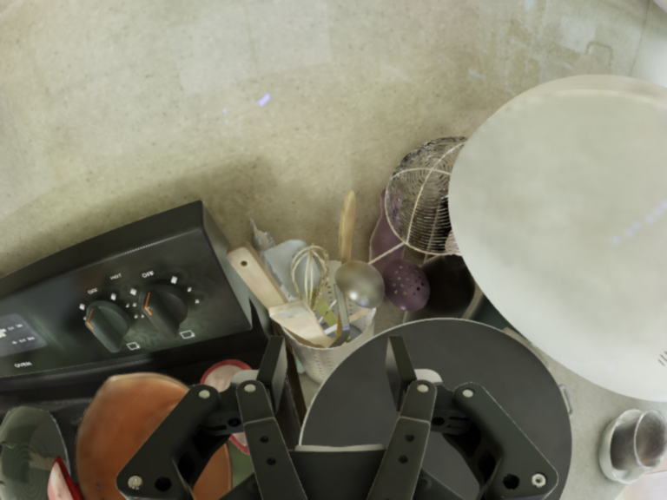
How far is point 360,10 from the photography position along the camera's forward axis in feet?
0.729

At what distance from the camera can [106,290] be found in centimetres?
24.1

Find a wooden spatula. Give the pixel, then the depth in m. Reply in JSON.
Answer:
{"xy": [304, 322], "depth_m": 0.250}

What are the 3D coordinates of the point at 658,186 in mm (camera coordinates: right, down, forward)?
(134, -26, 72)

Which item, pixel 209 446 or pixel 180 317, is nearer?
pixel 209 446

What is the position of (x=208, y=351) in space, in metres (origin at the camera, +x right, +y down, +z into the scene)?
(-0.177, 0.144, 0.388)

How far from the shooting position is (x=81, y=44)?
15.9 cm

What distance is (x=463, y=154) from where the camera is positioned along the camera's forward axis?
0.168m

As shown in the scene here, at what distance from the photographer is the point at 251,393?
106mm

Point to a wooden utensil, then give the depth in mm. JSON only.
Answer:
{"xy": [241, 263], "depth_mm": 279}

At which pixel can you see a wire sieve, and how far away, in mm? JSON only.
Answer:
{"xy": [388, 194], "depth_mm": 345}

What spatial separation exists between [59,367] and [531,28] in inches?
30.55

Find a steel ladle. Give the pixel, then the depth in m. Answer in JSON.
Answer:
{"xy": [347, 284], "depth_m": 0.294}

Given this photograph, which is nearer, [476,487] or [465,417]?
[465,417]

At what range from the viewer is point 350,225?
0.341 m

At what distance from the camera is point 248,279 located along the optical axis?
29.2cm

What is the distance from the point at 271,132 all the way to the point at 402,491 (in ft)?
1.029

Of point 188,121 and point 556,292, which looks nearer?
point 556,292

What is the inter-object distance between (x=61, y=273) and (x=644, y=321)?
470 mm

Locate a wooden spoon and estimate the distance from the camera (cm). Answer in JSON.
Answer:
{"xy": [347, 212], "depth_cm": 32.0}

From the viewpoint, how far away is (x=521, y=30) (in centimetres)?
25.8

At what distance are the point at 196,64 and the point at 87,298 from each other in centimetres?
25.3
